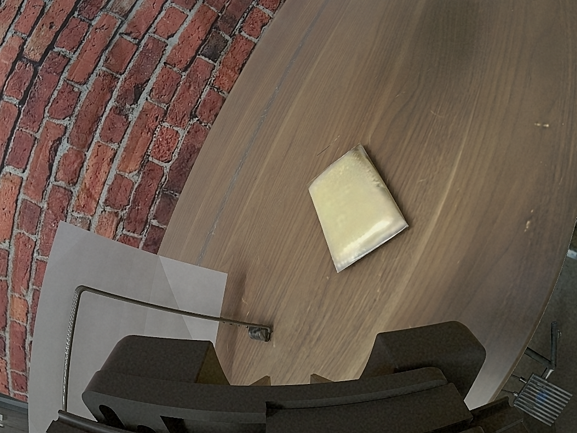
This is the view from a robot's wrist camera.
### Out of the dark wire file holder at <258, 329> and pixel <340, 344>, which one is the farther away?
the dark wire file holder at <258, 329>

### need distance pixel <319, 259> to the dark wire file holder at <258, 329>
Report lengths in m.
0.104 metres

### Camera distance of pixel <319, 259>? Report lengths in m.
0.293 metres

### camera distance: pixel <12, 386> less than pixel <283, 398>? Return a boolean.
false

### What distance is pixel <553, 368> from the camera at? Report lengths in m.
0.367 metres

### Is it the case that pixel <243, 230> lies farther from the camera than pixel <425, 295>? Return a boolean.
true

